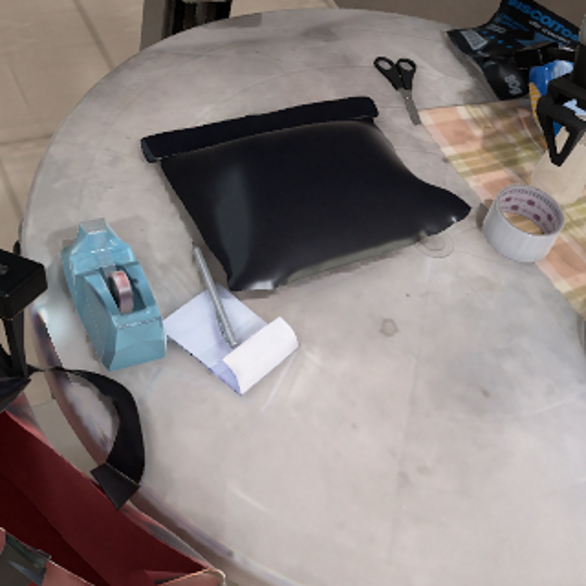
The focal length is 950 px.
From the camera's viewpoint, the closer of the white paper and the packing tape roll located at 515,195 is the white paper.
At its longest, the light blue tape dispenser located at 136,343 measures roughly 0.160 m.
The estimated width of the packing tape roll located at 515,195 is 0.085 m.
Between the black bag located at 303,193 and the light blue tape dispenser located at 136,343, the lens is nearest to the light blue tape dispenser.
